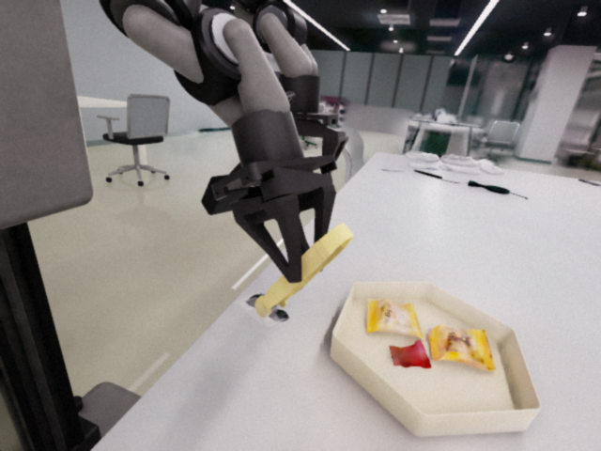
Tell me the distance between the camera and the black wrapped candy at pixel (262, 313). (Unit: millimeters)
About 313 mm.
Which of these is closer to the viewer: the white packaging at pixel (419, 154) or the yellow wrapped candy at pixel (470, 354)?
The yellow wrapped candy.
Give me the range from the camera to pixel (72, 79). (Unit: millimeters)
About 411 mm.
